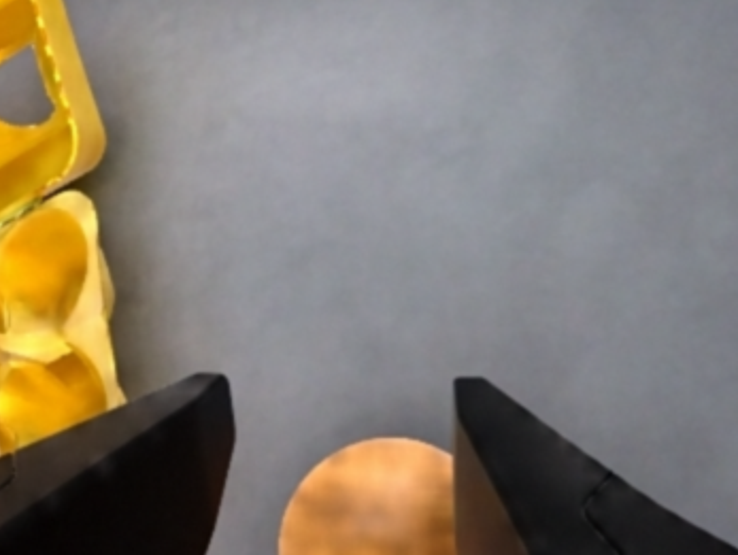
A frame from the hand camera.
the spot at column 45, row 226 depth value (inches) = 8.1
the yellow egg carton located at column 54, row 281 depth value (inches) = 8.5
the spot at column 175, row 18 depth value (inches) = 10.0
